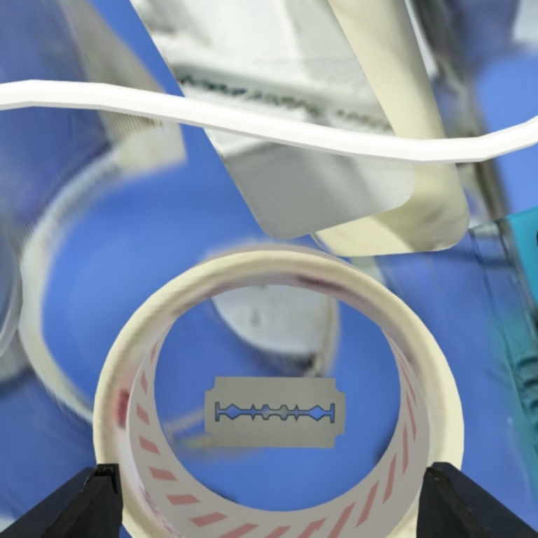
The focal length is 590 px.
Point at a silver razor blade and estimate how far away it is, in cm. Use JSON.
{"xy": [249, 387], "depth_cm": 17.2}
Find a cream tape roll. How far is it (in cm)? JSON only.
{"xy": [412, 444], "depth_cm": 15.3}
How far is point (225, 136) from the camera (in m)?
0.101
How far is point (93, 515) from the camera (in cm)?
7.9
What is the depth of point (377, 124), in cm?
10.1
